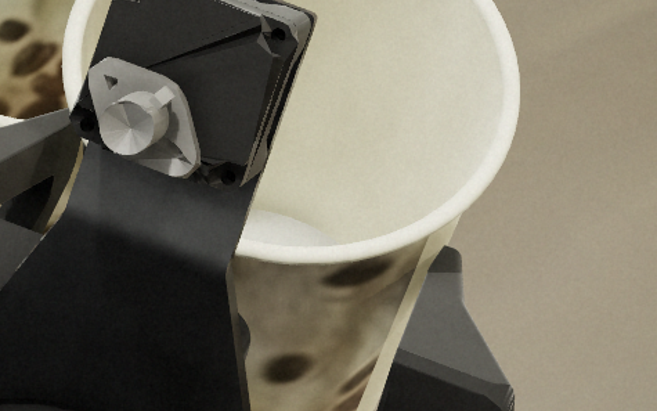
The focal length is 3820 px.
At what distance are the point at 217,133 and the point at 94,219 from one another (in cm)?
3.3

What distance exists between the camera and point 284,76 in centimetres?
52.6

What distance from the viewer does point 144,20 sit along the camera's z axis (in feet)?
1.720

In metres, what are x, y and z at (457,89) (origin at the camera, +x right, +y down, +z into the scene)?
(0.023, -0.021, 0.678)

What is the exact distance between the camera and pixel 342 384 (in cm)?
68.3

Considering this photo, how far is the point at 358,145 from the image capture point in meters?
0.712

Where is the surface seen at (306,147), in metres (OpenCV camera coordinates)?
(-0.004, -0.011, 0.719)

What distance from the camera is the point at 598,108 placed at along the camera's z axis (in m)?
0.881

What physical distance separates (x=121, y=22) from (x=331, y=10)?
0.168 m

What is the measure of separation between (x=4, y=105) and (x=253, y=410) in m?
0.196

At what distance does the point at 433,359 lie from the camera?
592 mm

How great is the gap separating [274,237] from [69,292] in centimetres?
17.7

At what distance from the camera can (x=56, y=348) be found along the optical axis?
56.4 cm

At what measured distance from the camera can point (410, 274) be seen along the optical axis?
656 millimetres

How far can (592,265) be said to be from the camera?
0.856 metres

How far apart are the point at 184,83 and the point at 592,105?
36.5 centimetres

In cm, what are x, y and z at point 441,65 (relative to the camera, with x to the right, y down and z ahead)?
(2.0, -2.5, 68.0)

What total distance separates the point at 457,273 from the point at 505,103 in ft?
0.100
